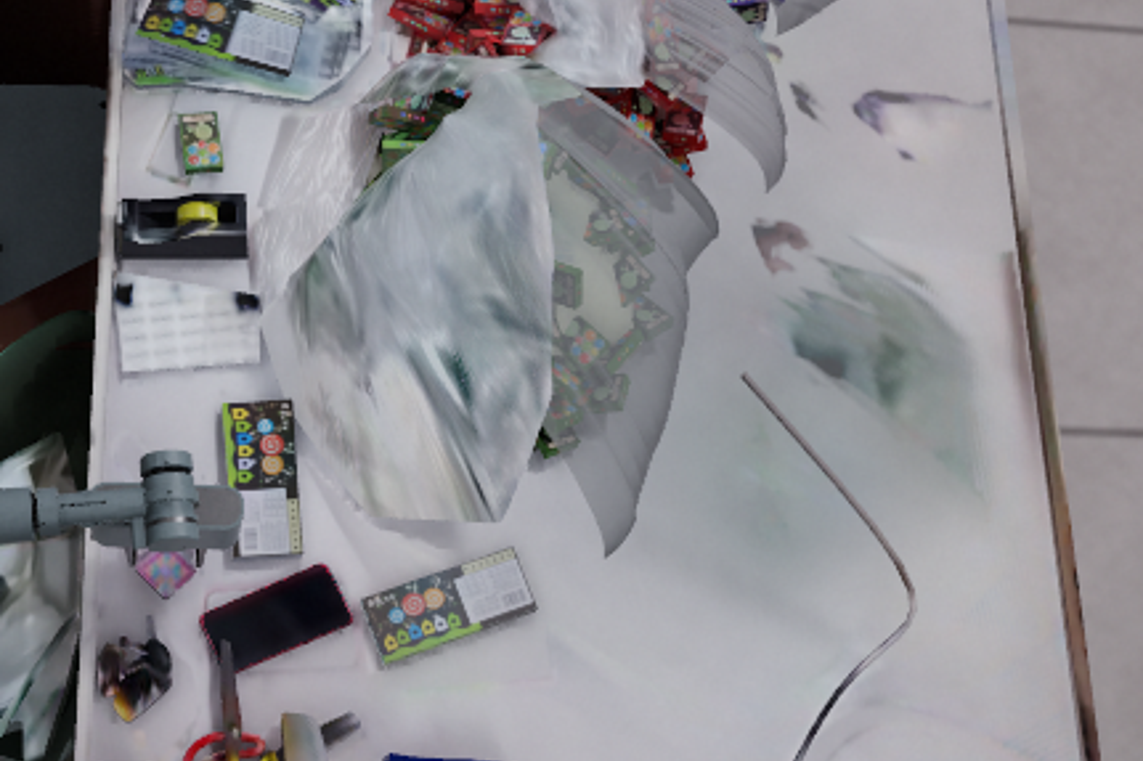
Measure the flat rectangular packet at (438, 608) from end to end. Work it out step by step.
Physical size: about 19.0 cm
Edge pixels: (371, 632), (524, 578)
Size in the image = sqrt((524 - 371)^2 + (632 - 578)^2) = 162 px
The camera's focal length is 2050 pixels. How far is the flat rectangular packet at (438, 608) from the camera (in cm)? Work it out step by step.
Distance = focal length * physical size / size in the image = 2050 * 19.0 / 162 = 240.4 cm
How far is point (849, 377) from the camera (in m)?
2.62
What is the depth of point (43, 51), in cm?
315.9
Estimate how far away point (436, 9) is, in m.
2.63
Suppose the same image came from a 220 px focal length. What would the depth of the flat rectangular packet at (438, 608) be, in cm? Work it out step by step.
Distance = focal length * physical size / size in the image = 220 * 19.0 / 162 = 25.8 cm
